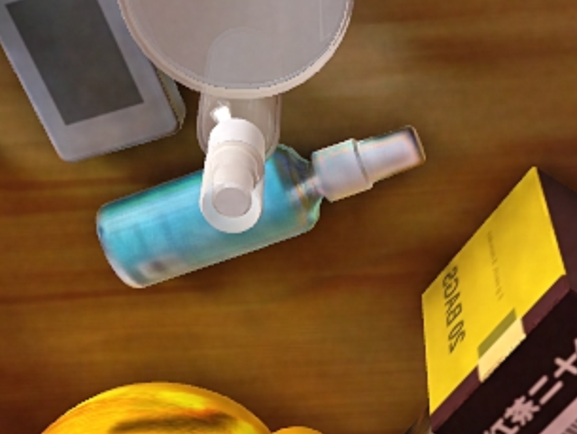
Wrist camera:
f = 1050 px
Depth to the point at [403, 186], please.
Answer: ~43.7 cm
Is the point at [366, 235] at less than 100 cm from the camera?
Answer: yes
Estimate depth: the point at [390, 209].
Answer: ~44.3 cm
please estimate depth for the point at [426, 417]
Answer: ~49.1 cm
